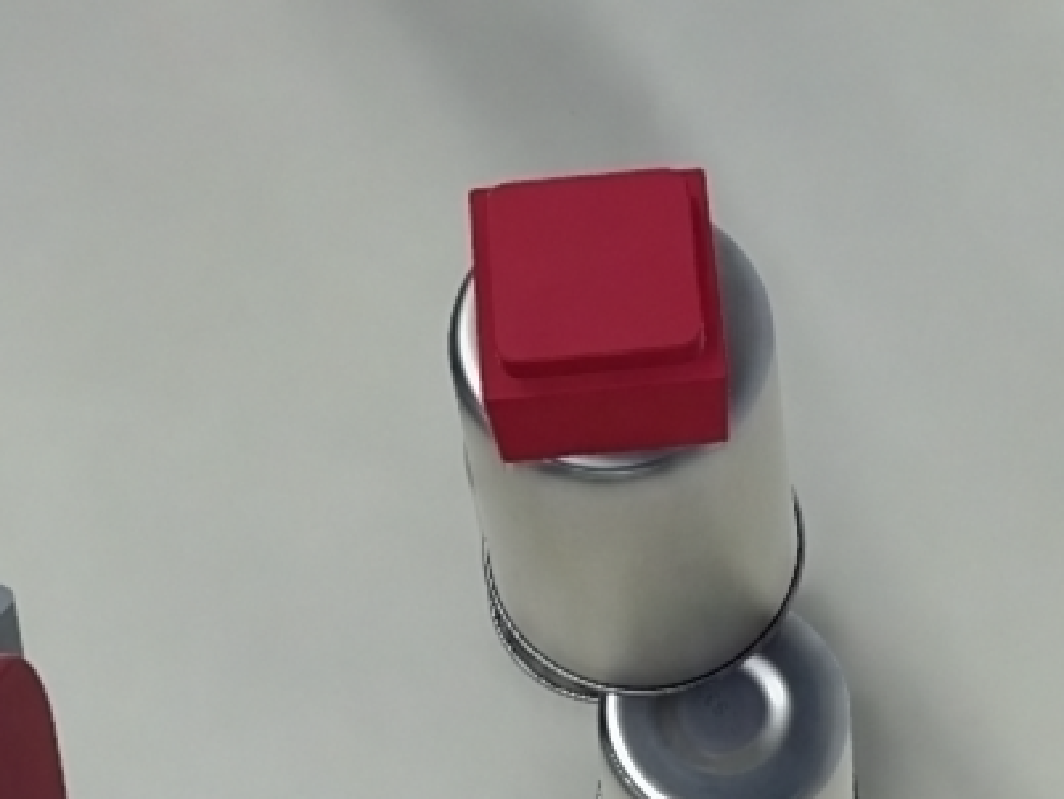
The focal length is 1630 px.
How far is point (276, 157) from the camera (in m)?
0.437
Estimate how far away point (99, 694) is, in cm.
38.9
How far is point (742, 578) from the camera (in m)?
0.273
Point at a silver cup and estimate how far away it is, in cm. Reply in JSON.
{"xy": [739, 787], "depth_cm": 29.4}
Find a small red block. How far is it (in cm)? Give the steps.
Pixel: (615, 281)
Endpoints: (584, 175), (610, 452)
Span in pixels = √((610 − 584)² + (452 − 175)²) = 278 px
True span ≈ 3.6 cm
Distance = focal length × true span ÷ span in pixels = 1630 × 3.6 ÷ 278 = 21.1 cm
